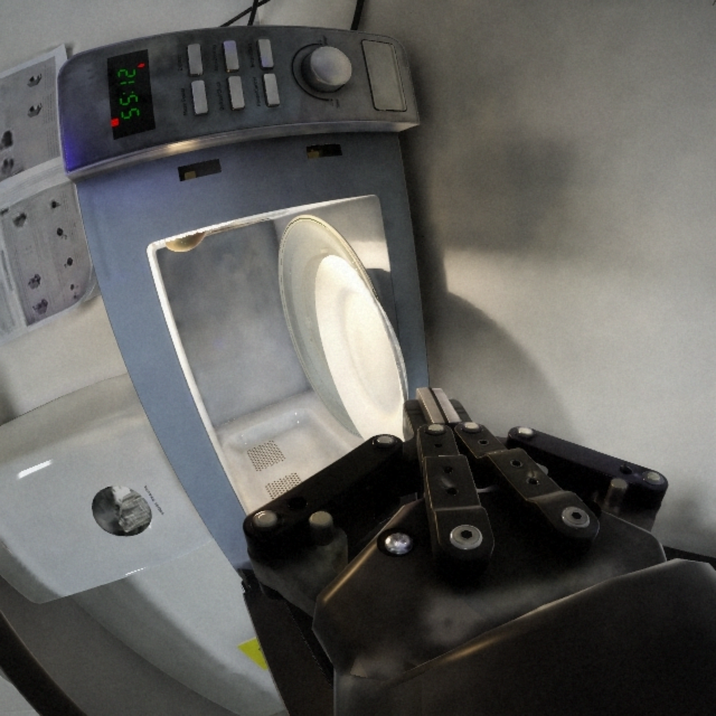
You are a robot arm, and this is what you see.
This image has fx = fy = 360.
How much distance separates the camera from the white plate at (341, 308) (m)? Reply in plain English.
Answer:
The camera is separated from the white plate at (341, 308) by 0.353 meters.
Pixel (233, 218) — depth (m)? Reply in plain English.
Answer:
Along the camera's viewing axis, pixel (233, 218) is 0.209 meters out.
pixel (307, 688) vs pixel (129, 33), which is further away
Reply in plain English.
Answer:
Of pixel (307, 688) and pixel (129, 33), the more remote from the camera is pixel (129, 33).
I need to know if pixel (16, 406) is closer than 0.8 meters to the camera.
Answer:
yes
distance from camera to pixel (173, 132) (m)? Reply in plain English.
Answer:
Along the camera's viewing axis, pixel (173, 132) is 0.152 meters out.
